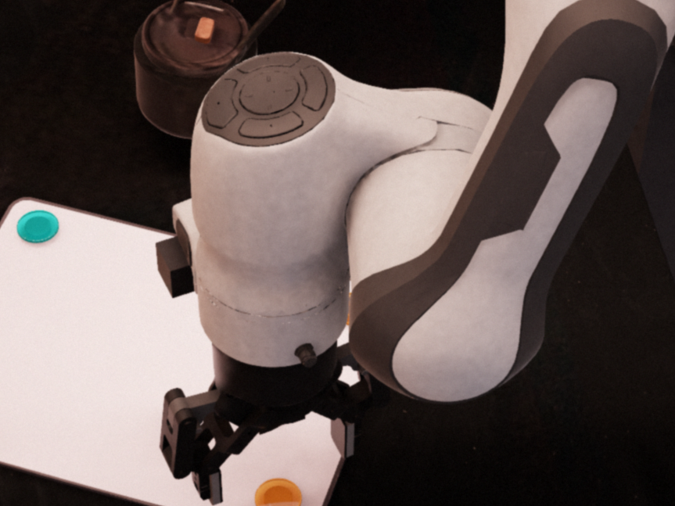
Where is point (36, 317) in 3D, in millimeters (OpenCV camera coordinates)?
(-215, 46, 1390)

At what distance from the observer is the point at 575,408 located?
134.6cm

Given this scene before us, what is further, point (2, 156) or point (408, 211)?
point (2, 156)

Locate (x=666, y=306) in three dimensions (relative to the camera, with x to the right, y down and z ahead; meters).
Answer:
(0.238, 0.039, 1.407)

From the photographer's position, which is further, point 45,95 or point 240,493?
point 45,95

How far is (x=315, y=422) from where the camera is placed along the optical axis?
1.33 meters

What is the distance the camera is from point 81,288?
1.41 metres

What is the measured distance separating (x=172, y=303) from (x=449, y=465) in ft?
0.78

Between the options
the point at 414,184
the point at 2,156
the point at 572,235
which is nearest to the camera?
the point at 572,235

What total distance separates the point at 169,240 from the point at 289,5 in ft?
1.59

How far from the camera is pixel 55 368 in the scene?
1.36m

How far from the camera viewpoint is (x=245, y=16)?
1.61 metres

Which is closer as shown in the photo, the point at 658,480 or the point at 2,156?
the point at 658,480

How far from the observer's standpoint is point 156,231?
1.45 metres

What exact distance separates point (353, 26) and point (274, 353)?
55.7 centimetres

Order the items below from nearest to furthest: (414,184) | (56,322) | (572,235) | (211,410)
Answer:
(572,235) → (414,184) → (211,410) → (56,322)

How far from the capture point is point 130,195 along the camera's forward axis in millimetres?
1474

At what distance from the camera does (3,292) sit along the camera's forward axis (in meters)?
1.41

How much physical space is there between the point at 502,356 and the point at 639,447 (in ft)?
1.21

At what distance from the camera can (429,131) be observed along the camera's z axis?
1029mm

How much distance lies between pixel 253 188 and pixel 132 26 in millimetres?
624

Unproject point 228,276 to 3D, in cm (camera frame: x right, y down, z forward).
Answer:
(-6.0, 1.3, 106.9)

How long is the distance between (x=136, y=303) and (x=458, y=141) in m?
0.43
